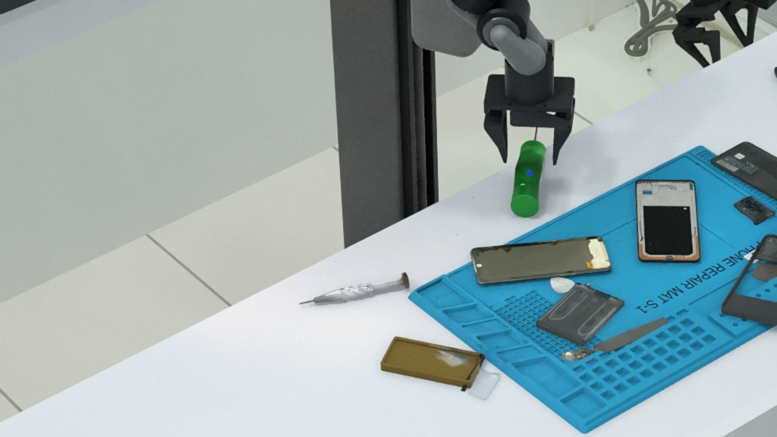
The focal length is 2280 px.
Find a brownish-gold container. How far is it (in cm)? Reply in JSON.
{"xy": [434, 360], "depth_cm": 249.6}
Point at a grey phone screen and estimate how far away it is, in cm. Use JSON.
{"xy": [504, 261], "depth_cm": 262.9}
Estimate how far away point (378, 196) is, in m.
3.253
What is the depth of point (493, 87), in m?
2.663
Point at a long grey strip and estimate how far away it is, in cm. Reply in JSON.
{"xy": [655, 325], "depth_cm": 253.2}
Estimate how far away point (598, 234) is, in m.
2.669
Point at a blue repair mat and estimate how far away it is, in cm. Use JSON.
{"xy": [492, 315], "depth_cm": 255.3}
